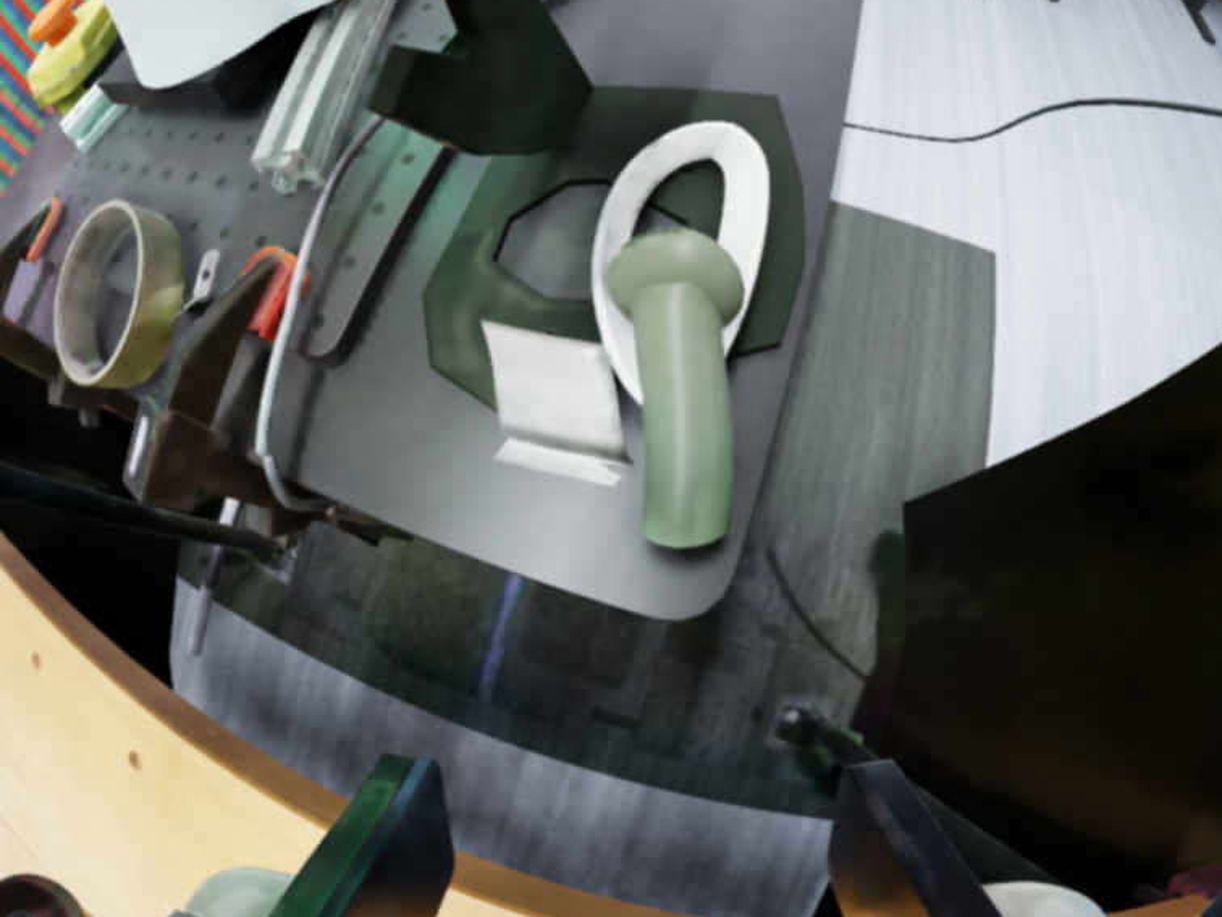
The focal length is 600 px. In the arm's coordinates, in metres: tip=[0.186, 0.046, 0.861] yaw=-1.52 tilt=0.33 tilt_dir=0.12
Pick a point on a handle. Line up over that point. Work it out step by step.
Handle: pixel (679, 282)
Spot straight below the gripper: (657, 602)
Offset right in the picture ~ 0.009 m
Offset up in the picture ~ 0.115 m
Picture right, in the arm's axes = (cos(yaw), sin(yaw)) = (cos(-1.52), sin(-1.52)) = (0.051, -0.999)
Picture up, in the arm's axes = (-sin(yaw), cos(yaw)) = (0.999, 0.051)
Move = offset right * picture right + offset up * picture up = 0.009 * (0.051, -0.999) + 0.115 * (0.999, 0.051) = (0.115, -0.003) m
New position = tip + move = (0.186, 0.046) + (0.115, -0.003) = (0.301, 0.043) m
Distance to move = sqrt(0.115**2 + (-0.003)**2) = 0.115 m
Lined up before the move (within 0.02 m)? 0.115 >= 0.02, so no
